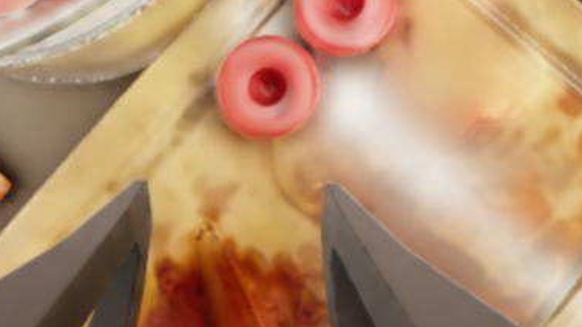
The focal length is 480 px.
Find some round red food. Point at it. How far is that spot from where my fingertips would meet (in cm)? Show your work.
Where the fingertips would meet: pixel (236, 201), depth ~ 11.7 cm
Round red food: pixel (261, 101), depth ~ 16.8 cm
Forward = object depth - fingertip depth = 16.8 - 11.7 = 5.1 cm
Right of the fingertips ~ 0.8 cm
Down from the fingertips ~ -2.7 cm
Distance = sqrt(forward**2 + right**2 + down**2) = sqrt(5.1**2 + 0.8**2 + (-2.7)**2) = 5.8 cm
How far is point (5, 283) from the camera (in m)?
0.068
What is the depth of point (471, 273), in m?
0.174
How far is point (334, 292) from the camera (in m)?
0.102
